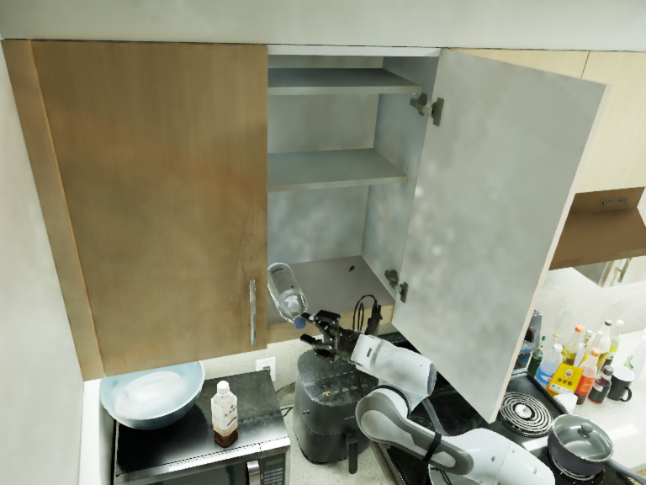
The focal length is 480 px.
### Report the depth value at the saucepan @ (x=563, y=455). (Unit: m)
Around 1.608 meters.

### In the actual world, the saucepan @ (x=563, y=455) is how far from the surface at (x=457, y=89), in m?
My estimate is 1.306 meters.

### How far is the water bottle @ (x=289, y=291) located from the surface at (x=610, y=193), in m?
About 1.001 meters apart.

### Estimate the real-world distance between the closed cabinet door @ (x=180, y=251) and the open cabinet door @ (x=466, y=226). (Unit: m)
Estimated: 0.645 meters.

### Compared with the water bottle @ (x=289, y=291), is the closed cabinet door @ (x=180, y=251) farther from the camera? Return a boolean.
False

